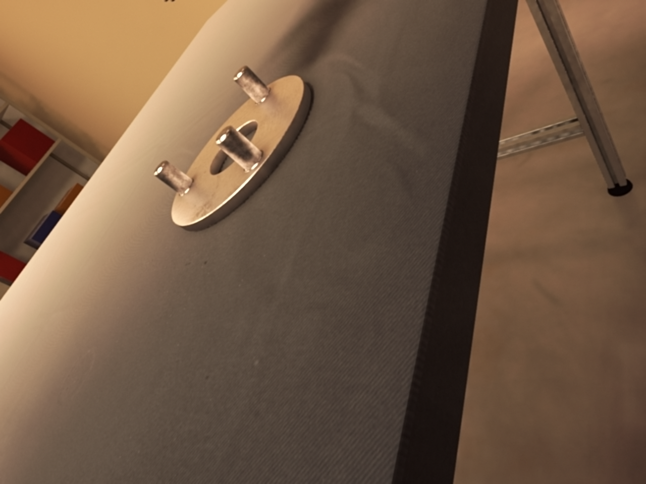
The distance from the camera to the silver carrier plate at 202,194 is 290 mm.
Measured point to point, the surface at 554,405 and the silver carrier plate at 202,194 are 943 mm apart.
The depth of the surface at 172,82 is 885 mm.
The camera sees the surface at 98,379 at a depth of 251 mm.
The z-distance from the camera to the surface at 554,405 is 911 mm.
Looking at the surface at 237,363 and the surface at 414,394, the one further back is the surface at 237,363.
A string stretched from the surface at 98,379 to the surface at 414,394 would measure 218 mm.
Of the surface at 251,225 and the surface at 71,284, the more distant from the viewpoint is the surface at 71,284.
